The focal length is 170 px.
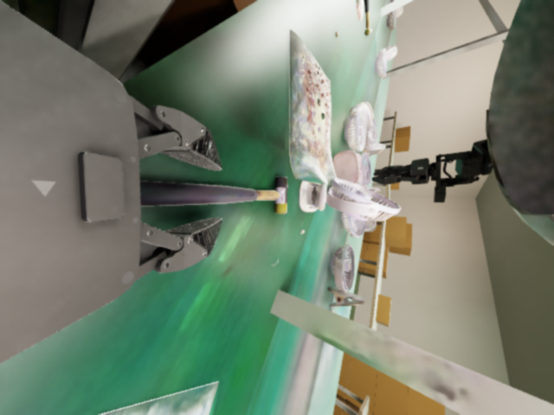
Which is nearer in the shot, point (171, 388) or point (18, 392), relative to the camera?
point (18, 392)

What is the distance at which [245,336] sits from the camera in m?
0.27

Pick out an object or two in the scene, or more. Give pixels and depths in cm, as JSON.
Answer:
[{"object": "white fan", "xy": [382, 65], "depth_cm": 112.0}, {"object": "dark handled hammer", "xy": [213, 195], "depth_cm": 18.3}]

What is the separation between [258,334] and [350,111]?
0.80m

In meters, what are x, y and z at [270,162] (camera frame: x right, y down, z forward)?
(-0.011, -0.078, 0.294)

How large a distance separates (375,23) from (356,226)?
4.312 ft

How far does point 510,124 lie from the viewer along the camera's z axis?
0.411ft

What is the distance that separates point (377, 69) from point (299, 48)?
117.6 cm

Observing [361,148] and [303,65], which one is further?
[361,148]

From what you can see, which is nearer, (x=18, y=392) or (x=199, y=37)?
(x=18, y=392)

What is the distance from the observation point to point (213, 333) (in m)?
0.22

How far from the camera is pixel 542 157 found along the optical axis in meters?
0.09

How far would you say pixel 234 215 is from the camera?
0.772 ft

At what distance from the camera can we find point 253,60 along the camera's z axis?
24.8cm

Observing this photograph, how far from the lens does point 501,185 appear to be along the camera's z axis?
129 mm

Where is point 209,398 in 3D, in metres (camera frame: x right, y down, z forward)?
(-0.086, 0.241, 0.214)

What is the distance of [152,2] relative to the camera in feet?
0.51

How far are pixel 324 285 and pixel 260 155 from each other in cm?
48.3
